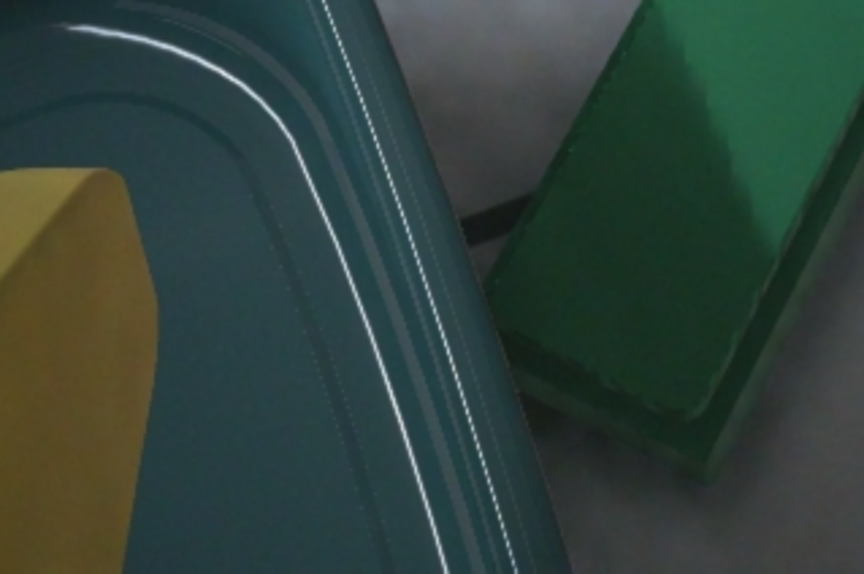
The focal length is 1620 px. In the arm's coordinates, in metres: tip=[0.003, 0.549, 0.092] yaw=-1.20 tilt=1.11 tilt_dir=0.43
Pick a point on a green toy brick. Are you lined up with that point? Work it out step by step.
Green toy brick: at (686, 282)
Going straight down, the gripper lands at: (736, 506)
Error right in the picture: about -0.004 m
Error up in the picture: about 0.021 m
Picture right, in the arm's axes = (cos(yaw), sin(yaw)) = (cos(-1.20), sin(-1.20)) = (0.362, -0.932)
Picture up, in the arm's axes = (-sin(yaw), cos(yaw)) = (0.932, 0.362)
Move = error right * picture right + error up * picture up = -0.004 * (0.362, -0.932) + 0.021 * (0.932, 0.362) = (0.018, 0.011) m
Target = tip + move = (0.003, 0.549) + (0.018, 0.011) = (0.021, 0.560) m
Length of the move = sqrt(0.018^2 + 0.011^2) = 0.021 m
Lined up (within 0.02 m)? 0.021 >= 0.02, so no
